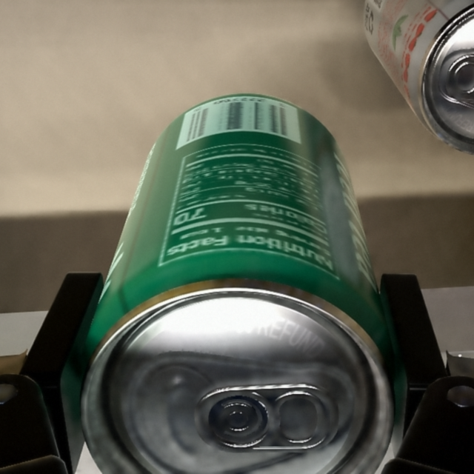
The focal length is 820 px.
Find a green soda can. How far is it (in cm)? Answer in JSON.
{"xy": [277, 321], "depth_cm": 13.5}
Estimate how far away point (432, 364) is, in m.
0.136
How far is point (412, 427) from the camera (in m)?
0.117
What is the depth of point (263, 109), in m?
0.201
